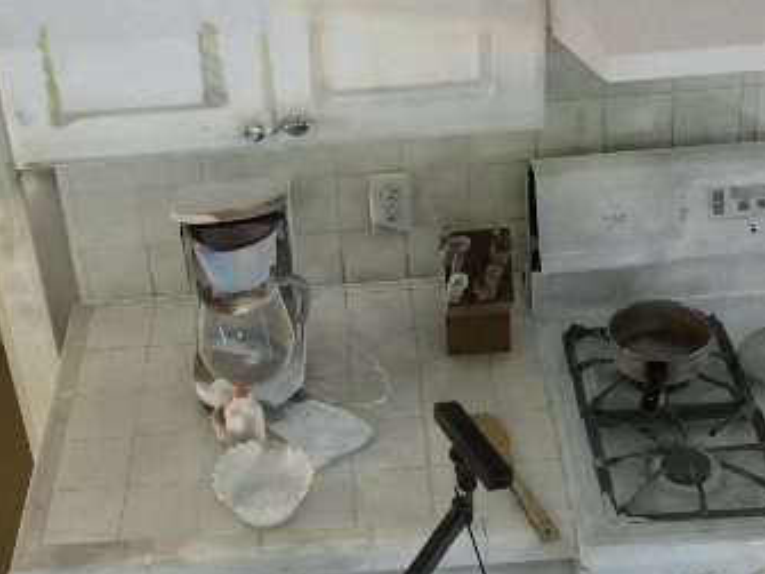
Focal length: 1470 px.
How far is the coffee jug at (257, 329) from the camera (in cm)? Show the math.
True span ≈ 14.1 cm
Edge pixels: (199, 329), (291, 329)
Span in pixels = 291 − 199 = 92 px
Distance = focal length × true span / span in pixels = 1470 × 14.1 / 92 = 225.3 cm
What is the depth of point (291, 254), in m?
2.235
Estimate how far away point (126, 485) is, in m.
2.158
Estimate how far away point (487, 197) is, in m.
2.458
